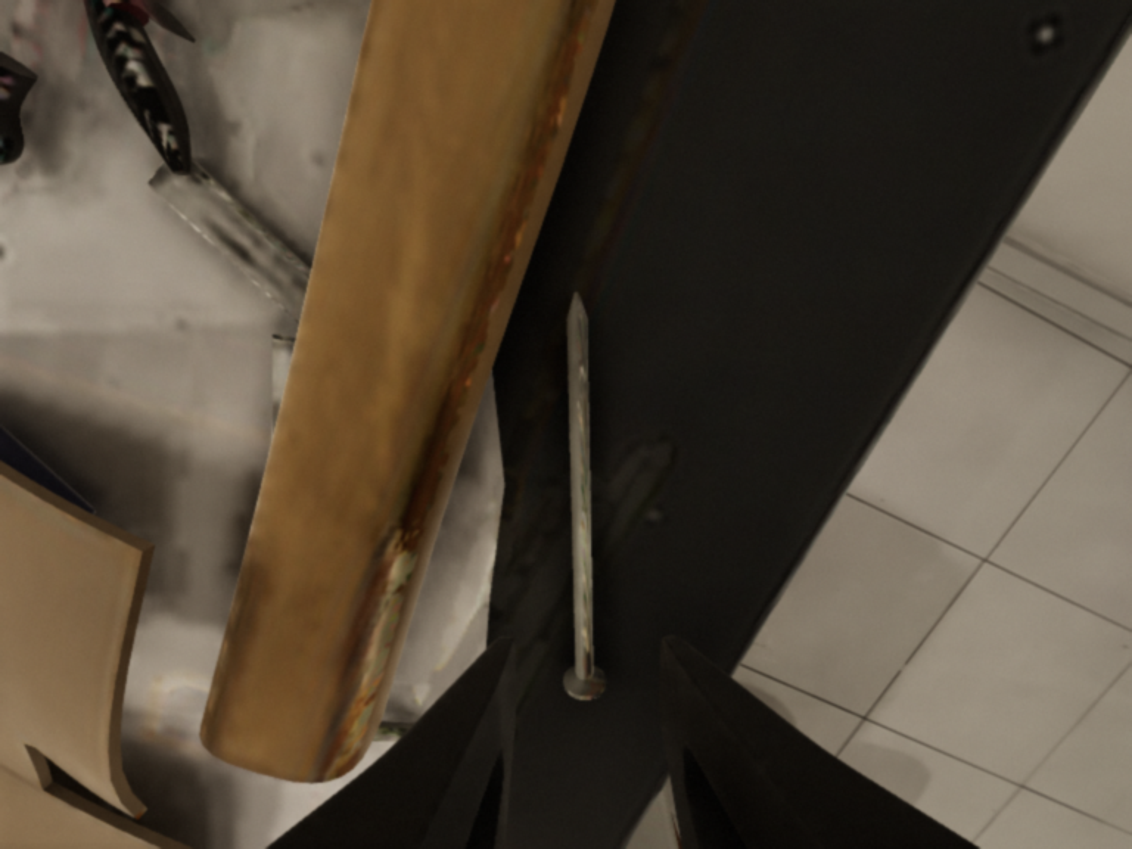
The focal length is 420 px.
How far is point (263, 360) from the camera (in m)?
0.086
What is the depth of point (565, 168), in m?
0.080
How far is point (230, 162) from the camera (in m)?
0.078
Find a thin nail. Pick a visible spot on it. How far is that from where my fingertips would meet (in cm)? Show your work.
Where the fingertips would meet: at (587, 668), depth ≈ 7.3 cm
Thin nail: at (582, 680), depth ≈ 9.5 cm
Forward = object depth - fingertip depth = 9.5 - 7.3 = 2.2 cm
Right of the fingertips ≈ 0.0 cm
Down from the fingertips ≈ 1.6 cm
Distance = √(forward² + right² + down²) = √(2.2² + 0.0² + 1.6²) = 2.7 cm
